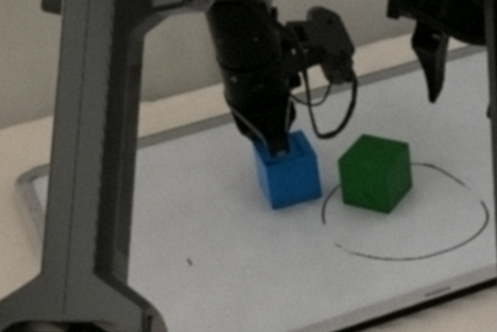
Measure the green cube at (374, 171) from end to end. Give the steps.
Actual size ≈ 6.7 cm
Endpoints: (367, 210), (382, 137)
Size in the image = √((382 − 367)² + (210 − 137)²) = 75 px
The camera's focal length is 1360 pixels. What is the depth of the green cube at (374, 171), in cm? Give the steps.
Depth = focal length × actual size ÷ size in the image = 1360 × 6.7 ÷ 75 = 121.5 cm
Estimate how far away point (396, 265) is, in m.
1.148
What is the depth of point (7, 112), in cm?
141.9
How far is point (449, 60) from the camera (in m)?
1.429
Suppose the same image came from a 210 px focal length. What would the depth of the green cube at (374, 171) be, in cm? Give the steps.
Depth = focal length × actual size ÷ size in the image = 210 × 6.7 ÷ 75 = 18.8 cm
